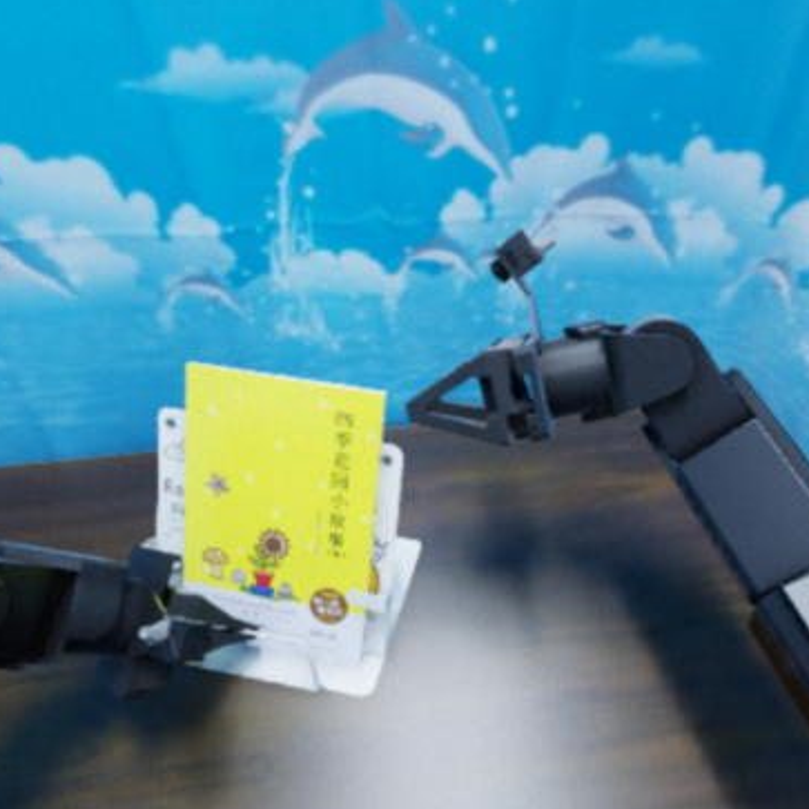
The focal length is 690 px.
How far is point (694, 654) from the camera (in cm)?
60.7
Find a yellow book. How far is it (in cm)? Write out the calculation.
Position in the image: (255, 556)
Edge pixels: (185, 505), (374, 523)
Span in pixels = sqrt((374 - 185)^2 + (523 - 505)^2) = 190 px
Actual span: about 16.2 cm
Depth = focal length * actual span / span in pixels = 690 * 16.2 / 190 = 58.8 cm
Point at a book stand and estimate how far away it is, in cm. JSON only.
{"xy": [259, 658], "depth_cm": 59.1}
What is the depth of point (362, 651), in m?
0.584
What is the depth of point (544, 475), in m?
0.749
